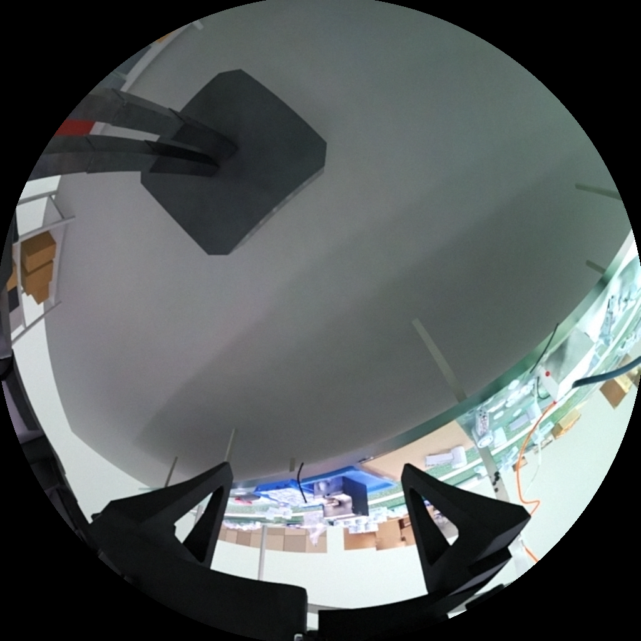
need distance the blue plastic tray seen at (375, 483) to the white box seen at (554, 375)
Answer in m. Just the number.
0.736
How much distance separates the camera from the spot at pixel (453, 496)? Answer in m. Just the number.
0.057
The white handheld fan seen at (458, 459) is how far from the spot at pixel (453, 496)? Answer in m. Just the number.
0.731
